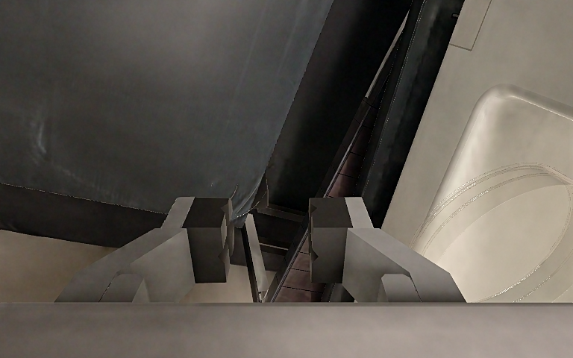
**Is point (89, 289) in front of point (453, 107), as seen from the camera? True or false?**
True.

**Give me the direct distance from point (255, 22) to point (477, 24). Measure in cm.**
About 10.3 cm.

**I want to know how far point (56, 106) is from the camera. Measure in cm.**
About 18.5 cm.

**dist point (453, 107) to point (203, 37) (cm)?**
About 12.6 cm.

**What depth does the camera see point (255, 22) at (cm)?**
About 18.4 cm.

**Verify: point (477, 24) has smaller depth from the camera than point (28, 182). True or false?**
True.

